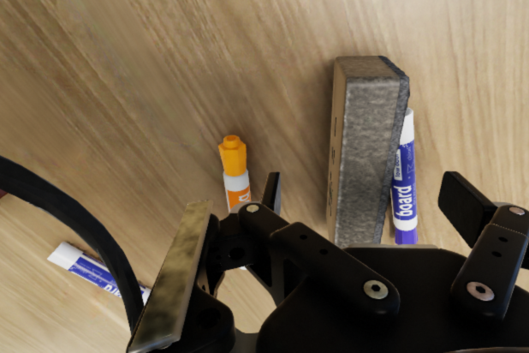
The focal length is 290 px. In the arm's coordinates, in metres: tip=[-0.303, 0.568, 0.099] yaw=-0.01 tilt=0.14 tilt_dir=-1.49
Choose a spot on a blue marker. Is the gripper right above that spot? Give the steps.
Blue marker: at (100, 272)
Where the gripper would land: (346, 144)
Gap right in the image: about -0.211 m
Gap up in the image: about -0.121 m
Image right, in the arm's axes = (cos(yaw), sin(yaw)) = (cos(-0.01), sin(-0.01)) = (1.000, -0.010)
Image up, in the arm's axes = (-sin(yaw), cos(yaw)) = (0.010, 1.000)
Move = gap right * image right + gap up * image up = -0.211 * (1.000, -0.010) + (-0.121) * (0.010, 1.000) = (-0.212, -0.119) m
New position = tip + move = (-0.303, 0.568) + (-0.212, -0.119) = (-0.515, 0.449) m
Length of the move = sqrt((-0.212)^2 + (-0.119)^2) = 0.243 m
Lined up (within 0.02 m)? 0.243 >= 0.02, so no
